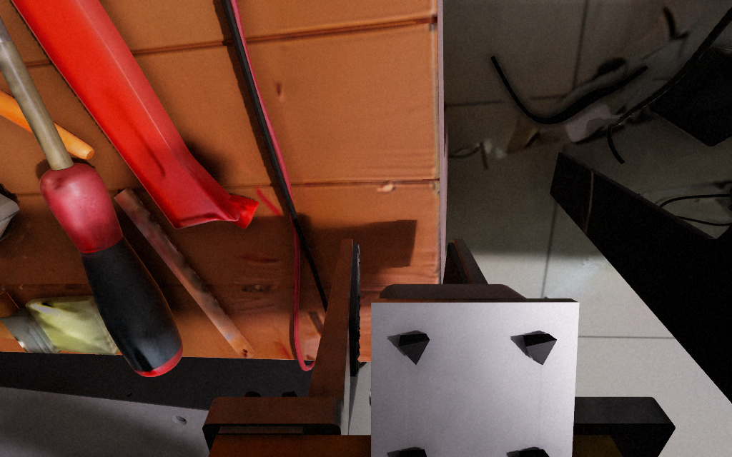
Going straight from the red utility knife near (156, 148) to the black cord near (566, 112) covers 0.458 meters.
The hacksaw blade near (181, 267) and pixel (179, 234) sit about 0.019 meters from each other.
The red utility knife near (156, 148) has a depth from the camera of 0.156 meters.
